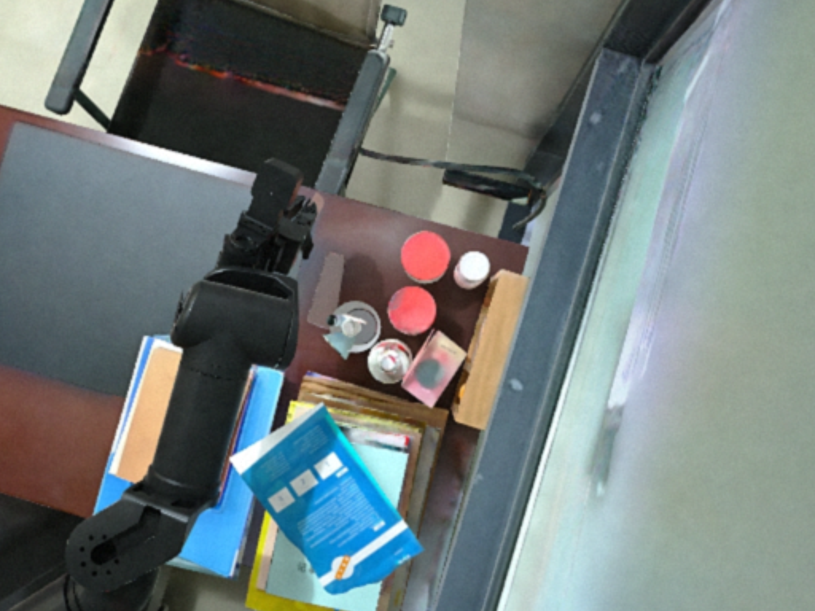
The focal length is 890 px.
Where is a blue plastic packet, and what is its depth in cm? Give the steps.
Location: (331, 514)
Endpoints: (275, 430), (380, 582)
Span in the image = sqrt((380 - 275)^2 + (582 - 430)^2) = 185 px
Physical span: about 23.1 cm
Depth = focal length * physical span / span in the image = 890 * 23.1 / 185 = 111.1 cm
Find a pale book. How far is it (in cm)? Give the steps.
Location: (395, 443)
Endpoints: (342, 432), (404, 445)
Span in the image = sqrt((404 - 342)^2 + (445 - 432)^2) = 63 px
Physical span: about 8.1 cm
Depth = focal length * physical span / span in the image = 890 * 8.1 / 63 = 114.4 cm
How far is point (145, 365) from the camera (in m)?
1.358
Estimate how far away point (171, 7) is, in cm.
181.1
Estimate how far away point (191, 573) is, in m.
2.121
